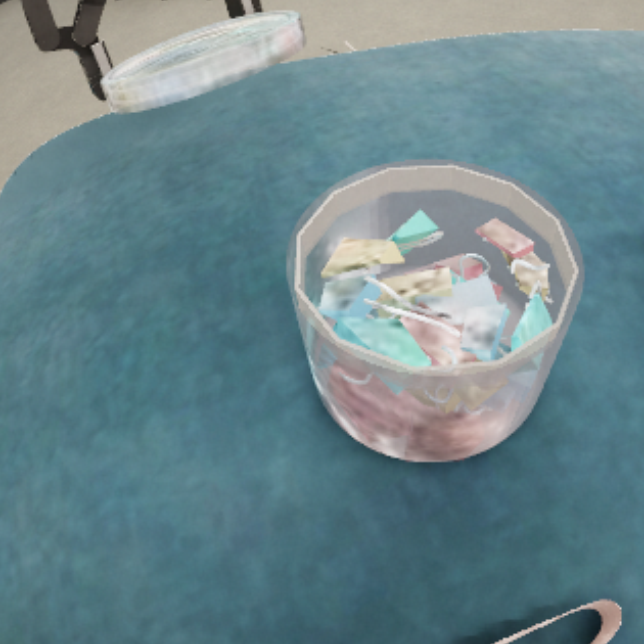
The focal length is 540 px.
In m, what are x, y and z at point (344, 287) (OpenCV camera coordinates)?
(0.008, -0.012, 0.192)

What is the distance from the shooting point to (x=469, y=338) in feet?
0.582

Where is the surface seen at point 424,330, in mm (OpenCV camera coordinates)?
(35, 3, 182)

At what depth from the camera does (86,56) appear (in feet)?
0.799

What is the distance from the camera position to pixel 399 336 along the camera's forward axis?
174 millimetres

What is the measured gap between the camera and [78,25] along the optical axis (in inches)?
9.03

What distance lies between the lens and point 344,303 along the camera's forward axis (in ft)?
0.609

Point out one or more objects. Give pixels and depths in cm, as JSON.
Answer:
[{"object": "pale yellow square", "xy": [371, 256], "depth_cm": 18.5}]

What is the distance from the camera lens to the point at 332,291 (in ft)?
0.632

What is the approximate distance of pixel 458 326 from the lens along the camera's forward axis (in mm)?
187

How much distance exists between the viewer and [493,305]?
18.2cm
